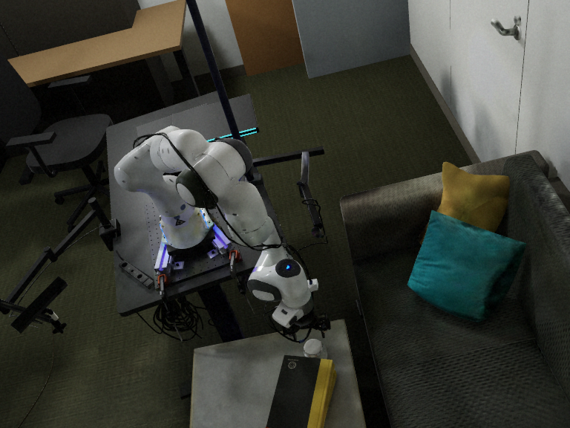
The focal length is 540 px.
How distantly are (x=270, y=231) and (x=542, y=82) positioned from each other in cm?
118.0

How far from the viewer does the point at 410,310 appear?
189.9cm

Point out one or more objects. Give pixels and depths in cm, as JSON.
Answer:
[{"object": "teal cushion", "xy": [461, 281], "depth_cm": 178.1}, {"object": "black book", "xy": [300, 409], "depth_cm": 161.6}]

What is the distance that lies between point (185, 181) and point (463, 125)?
2.174m

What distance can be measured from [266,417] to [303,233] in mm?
1316

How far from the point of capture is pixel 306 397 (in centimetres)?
163.9

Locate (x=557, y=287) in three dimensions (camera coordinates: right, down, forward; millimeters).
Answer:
(788, 211, 1572)

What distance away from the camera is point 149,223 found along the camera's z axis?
2.040 metres

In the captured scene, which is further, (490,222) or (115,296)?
(115,296)

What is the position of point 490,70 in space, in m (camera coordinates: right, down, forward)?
(0.921, -0.639, 2.434)

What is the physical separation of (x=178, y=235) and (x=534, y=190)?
116.4 cm

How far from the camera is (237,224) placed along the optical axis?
1391 millimetres

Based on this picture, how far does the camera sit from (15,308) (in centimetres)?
161.1

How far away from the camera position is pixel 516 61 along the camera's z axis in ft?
6.993

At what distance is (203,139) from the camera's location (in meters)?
1.420

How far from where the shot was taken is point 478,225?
6.279 ft

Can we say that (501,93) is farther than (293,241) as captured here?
No

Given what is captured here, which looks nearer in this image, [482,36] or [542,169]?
[542,169]
